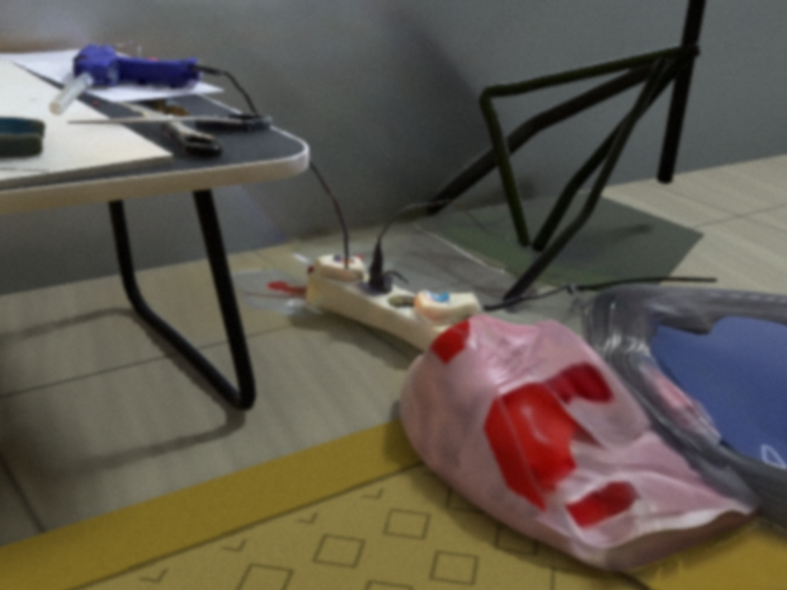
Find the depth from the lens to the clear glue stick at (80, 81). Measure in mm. 792 mm
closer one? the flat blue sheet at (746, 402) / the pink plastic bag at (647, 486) the pink plastic bag
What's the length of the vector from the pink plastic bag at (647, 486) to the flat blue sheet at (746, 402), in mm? 197 mm
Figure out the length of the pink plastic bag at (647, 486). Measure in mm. 264 mm
